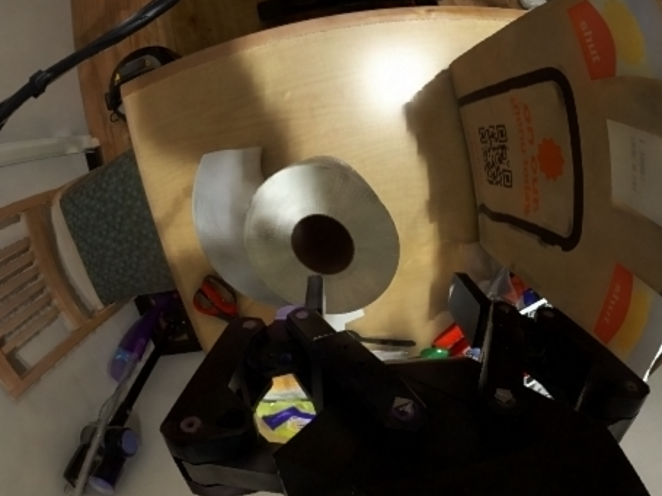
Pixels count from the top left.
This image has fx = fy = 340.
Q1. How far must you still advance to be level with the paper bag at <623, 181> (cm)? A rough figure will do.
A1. 3 cm.

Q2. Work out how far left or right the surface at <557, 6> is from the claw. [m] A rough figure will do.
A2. Right 0.15 m.

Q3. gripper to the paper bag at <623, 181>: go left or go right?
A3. Right.

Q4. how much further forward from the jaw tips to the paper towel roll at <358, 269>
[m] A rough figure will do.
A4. 0.07 m.

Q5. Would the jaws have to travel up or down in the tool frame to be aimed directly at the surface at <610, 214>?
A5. Up.

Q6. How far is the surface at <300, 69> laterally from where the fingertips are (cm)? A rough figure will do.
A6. Left 7 cm.

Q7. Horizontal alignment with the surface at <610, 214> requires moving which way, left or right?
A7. Right.

